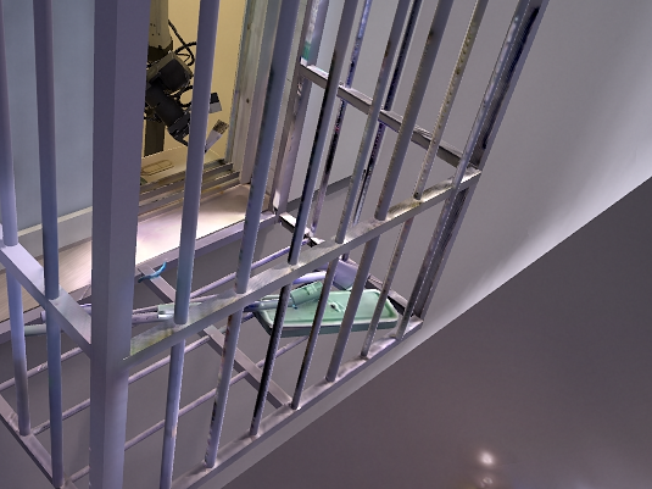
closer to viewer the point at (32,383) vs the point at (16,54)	the point at (16,54)
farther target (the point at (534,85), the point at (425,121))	the point at (534,85)
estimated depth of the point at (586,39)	280 cm
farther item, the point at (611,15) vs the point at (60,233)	the point at (611,15)
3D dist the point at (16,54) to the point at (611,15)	237 cm
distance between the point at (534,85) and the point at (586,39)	34 cm
